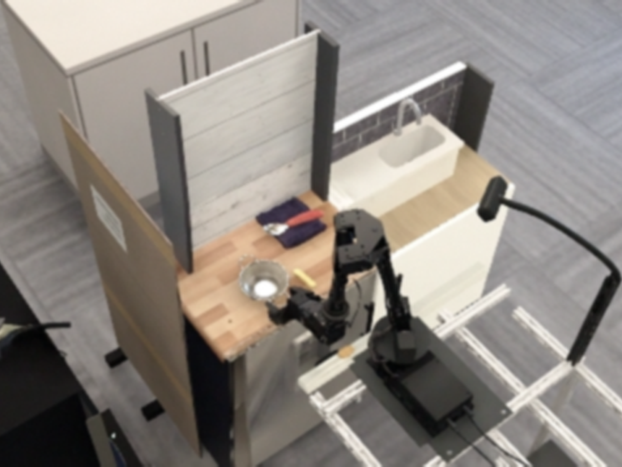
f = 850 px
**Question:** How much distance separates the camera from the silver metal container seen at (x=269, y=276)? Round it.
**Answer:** 168 cm.

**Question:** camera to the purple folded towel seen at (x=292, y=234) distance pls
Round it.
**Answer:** 175 cm.

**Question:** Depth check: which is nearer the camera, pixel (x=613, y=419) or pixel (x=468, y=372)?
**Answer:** Pixel (x=468, y=372).

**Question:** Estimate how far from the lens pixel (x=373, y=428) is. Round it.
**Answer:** 214 cm.

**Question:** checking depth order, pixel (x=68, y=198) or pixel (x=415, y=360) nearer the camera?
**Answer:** Pixel (x=415, y=360).

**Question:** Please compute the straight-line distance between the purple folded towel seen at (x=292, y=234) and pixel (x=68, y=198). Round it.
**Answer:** 112 cm.

